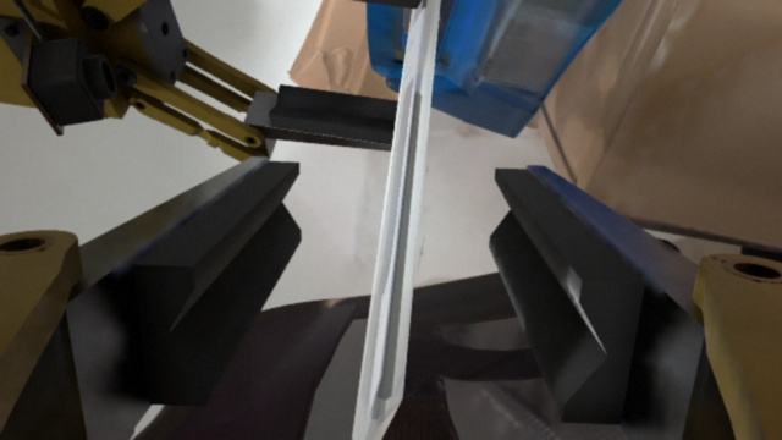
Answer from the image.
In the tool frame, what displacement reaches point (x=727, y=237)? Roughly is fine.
The hand-frame displacement from the fingertips to point (x=727, y=237) is 18cm right, 6cm down and 16cm forward.
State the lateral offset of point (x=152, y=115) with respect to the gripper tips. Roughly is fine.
The lateral shift required before the jaws line up with point (x=152, y=115) is 12cm left.
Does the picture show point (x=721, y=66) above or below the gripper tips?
In the picture, point (x=721, y=66) is above the gripper tips.
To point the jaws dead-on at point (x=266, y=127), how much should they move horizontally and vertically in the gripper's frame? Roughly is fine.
Centering the claw on point (x=266, y=127) means moving it 6cm left and 0cm up.
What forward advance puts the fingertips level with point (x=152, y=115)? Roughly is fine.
The gripper's remaining advance to be level with point (x=152, y=115) is 12cm.
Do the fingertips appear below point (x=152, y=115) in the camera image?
Yes.
